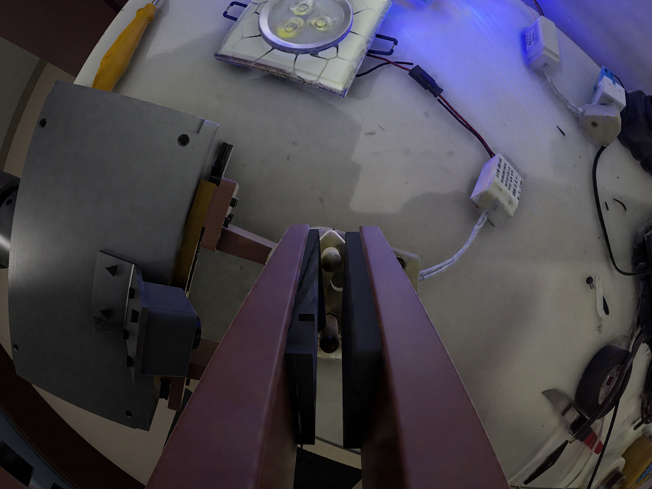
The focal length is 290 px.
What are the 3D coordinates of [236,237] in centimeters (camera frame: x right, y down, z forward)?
(-3.5, -0.3, 10.9)

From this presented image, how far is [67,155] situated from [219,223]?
71mm

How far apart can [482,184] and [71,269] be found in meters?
0.191

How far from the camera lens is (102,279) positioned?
0.284 feet

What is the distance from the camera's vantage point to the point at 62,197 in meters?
0.079

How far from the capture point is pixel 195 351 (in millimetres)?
121

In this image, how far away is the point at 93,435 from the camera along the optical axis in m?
0.989

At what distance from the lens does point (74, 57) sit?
2.023ft

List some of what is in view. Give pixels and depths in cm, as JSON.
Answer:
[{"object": "white driver box", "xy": [494, 175], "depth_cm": 12.5}, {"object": "red handled knife", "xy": [567, 409], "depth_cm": 15.6}, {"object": "off-white angled plug", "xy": [604, 113], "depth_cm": 11.8}, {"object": "unlit square spotlight", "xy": [318, 45], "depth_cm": 13.3}, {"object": "yellow handled screwdriver", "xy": [119, 50], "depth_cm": 13.6}]

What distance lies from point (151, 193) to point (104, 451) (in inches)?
75.20

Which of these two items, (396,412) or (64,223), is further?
(64,223)

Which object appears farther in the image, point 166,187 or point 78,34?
point 78,34

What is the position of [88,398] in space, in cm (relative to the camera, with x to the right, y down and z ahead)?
(-11.2, 7.3, 9.0)

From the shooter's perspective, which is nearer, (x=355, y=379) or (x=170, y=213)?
(x=355, y=379)

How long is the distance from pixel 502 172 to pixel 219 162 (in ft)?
0.461

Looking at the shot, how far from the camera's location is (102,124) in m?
0.080

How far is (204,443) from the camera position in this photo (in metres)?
0.018

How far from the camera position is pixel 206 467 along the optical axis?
1.6cm
